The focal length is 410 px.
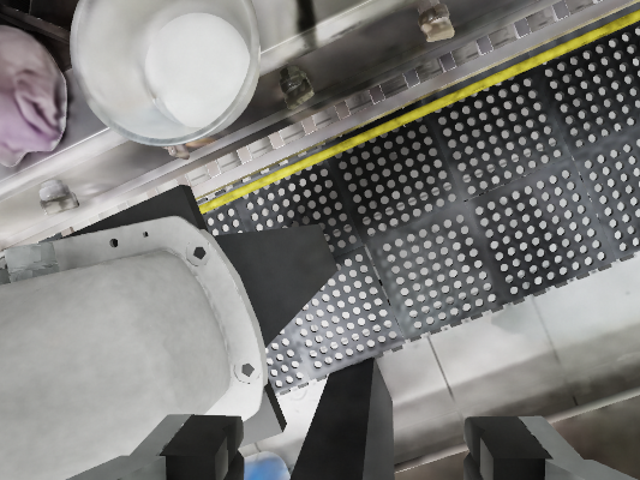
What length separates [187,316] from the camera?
0.24 meters

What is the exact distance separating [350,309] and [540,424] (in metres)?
1.11

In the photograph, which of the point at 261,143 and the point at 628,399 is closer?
the point at 628,399

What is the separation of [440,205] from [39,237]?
0.91 m

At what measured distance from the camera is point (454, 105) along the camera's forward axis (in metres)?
1.09

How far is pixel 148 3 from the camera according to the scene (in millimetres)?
372

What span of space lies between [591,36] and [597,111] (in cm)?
19.1

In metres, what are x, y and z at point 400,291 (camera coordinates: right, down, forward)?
(0.226, 0.142, 1.146)

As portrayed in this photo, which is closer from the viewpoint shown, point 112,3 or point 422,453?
point 112,3

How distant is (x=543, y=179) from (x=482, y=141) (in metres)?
0.19

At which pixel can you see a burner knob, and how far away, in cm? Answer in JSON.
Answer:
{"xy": [431, 18], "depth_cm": 44.9}

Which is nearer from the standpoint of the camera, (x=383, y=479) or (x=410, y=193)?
(x=383, y=479)

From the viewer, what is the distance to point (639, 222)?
1.03 metres

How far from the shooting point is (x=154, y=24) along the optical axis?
387 millimetres

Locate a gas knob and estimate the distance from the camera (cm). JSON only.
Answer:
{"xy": [293, 87], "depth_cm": 48.3}

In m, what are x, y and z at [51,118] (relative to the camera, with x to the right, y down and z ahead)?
(-0.253, -0.115, 0.403)

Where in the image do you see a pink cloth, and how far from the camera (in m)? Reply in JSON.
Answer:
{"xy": [6, 63], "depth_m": 0.397}

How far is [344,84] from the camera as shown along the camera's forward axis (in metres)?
0.60

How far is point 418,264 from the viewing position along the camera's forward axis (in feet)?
3.72

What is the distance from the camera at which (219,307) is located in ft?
0.86
